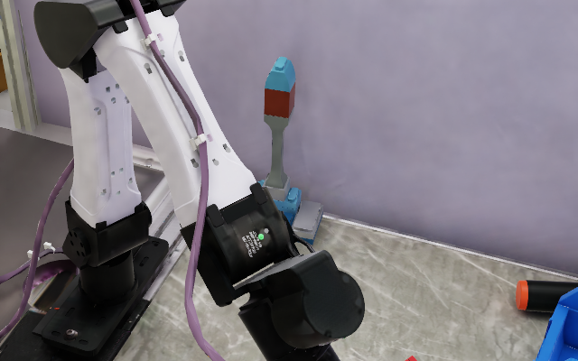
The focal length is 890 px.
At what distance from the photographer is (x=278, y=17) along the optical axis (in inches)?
44.14

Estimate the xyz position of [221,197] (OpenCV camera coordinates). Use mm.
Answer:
(-57, 14, 753)

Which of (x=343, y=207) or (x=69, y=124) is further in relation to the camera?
(x=69, y=124)

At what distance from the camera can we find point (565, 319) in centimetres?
103.8

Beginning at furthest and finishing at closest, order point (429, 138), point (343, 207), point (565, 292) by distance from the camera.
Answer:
point (343, 207)
point (429, 138)
point (565, 292)

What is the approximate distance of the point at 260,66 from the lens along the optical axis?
117.7 centimetres

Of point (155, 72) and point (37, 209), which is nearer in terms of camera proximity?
point (155, 72)

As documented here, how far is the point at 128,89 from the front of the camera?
2.538 feet

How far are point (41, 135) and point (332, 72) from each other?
48.2cm

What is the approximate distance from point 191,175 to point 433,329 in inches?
17.83

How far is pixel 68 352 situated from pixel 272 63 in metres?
0.44

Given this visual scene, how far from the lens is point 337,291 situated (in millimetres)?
705

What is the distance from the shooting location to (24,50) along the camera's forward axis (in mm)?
1292

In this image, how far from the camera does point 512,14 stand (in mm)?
1016

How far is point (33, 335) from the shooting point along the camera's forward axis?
103.9cm

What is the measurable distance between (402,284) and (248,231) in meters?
0.42

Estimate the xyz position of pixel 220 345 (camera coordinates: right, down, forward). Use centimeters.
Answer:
(-8.0, 19.3, 104.4)

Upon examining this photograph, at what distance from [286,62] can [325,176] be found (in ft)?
0.72

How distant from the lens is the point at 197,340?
686 millimetres

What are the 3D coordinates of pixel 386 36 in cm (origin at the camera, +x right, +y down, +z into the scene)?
(11.9, -17.5, 108.6)

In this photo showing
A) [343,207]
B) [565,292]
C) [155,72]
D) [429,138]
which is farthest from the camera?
[343,207]

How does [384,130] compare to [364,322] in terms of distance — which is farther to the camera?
[384,130]

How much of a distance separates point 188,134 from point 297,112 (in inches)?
18.25
